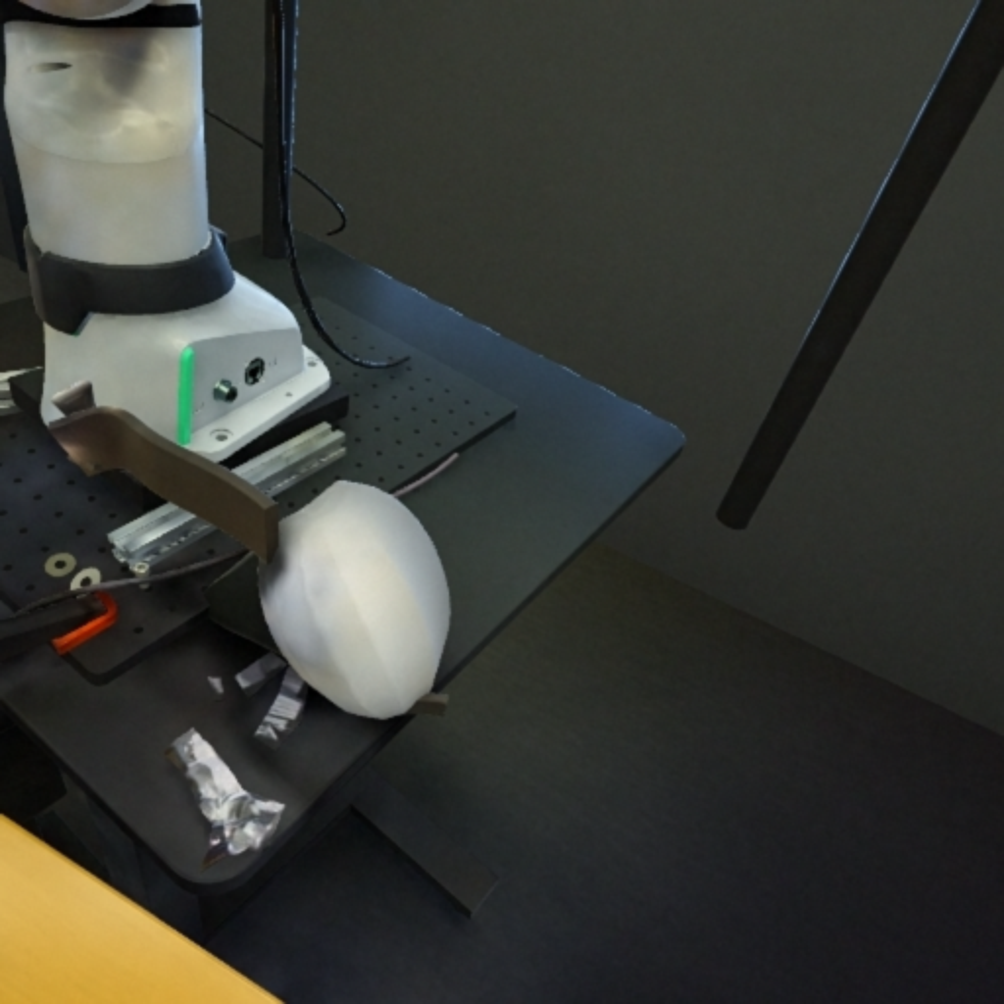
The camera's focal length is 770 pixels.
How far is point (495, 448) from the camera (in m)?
0.736
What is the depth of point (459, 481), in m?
0.689
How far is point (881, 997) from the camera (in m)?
1.370
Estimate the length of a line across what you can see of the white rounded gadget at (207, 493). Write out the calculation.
Actual size ≈ 27.7 cm
Opposite edges: (59, 392), (441, 652)
Size in pixels = √((441 - 59)² + (652 - 392)²) = 462 px
